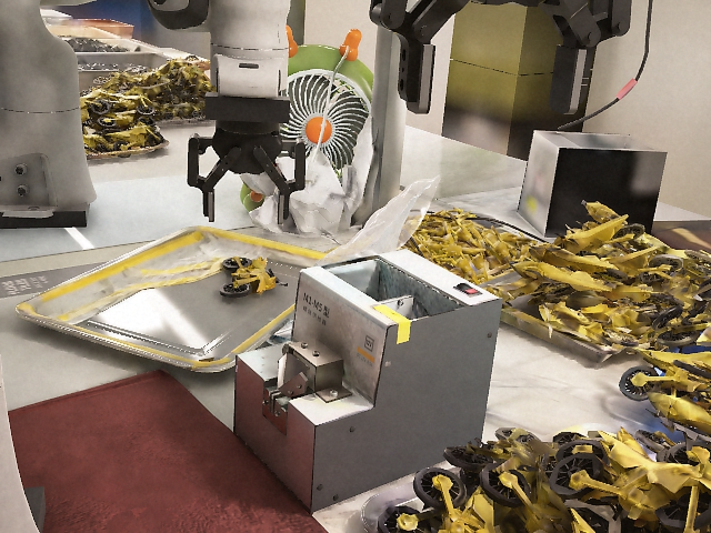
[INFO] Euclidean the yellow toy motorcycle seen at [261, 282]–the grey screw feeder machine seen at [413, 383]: 37.6 cm
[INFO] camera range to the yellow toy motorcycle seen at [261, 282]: 93.0 cm
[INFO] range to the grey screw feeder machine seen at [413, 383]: 59.6 cm
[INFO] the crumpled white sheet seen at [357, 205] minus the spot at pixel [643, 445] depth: 43.7 cm
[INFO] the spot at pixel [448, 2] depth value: 40.7 cm
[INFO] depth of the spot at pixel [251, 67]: 83.3 cm
